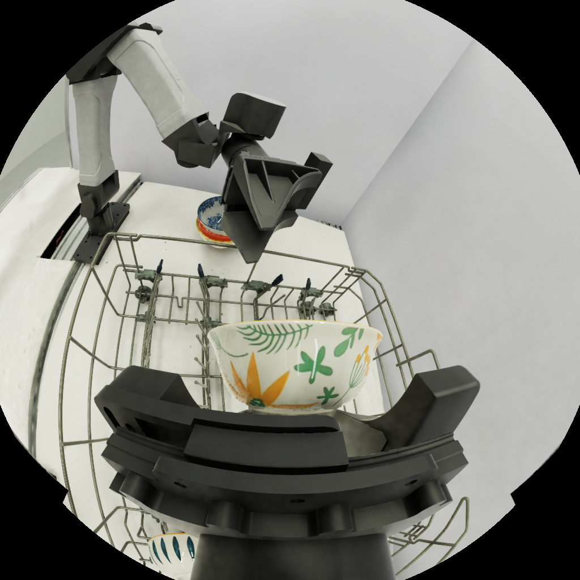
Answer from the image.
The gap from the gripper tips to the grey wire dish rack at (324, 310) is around 323 millimetres.
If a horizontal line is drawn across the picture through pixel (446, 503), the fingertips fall above it.
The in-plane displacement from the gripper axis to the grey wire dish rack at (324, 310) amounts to 70 millimetres right and 45 millimetres down.
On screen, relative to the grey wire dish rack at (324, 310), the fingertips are lower.
